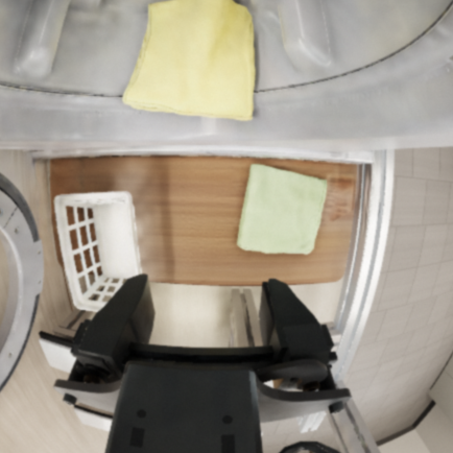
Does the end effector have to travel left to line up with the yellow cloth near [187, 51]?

Yes.

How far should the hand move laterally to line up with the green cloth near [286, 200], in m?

right by 0.094

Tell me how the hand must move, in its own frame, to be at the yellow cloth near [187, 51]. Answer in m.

left by 0.016, then up by 0.122, then forward by 0.103

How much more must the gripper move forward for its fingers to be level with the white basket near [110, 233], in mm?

176

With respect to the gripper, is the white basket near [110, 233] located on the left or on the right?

left

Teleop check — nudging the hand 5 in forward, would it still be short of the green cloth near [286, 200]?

Yes.

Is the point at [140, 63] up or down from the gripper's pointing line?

up

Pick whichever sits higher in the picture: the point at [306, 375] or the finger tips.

The finger tips.

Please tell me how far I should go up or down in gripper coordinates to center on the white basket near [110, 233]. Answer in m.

down by 0.082

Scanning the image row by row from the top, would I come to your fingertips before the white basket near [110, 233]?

No.

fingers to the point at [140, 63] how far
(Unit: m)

0.170

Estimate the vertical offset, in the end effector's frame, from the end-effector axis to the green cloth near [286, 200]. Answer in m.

down by 0.037

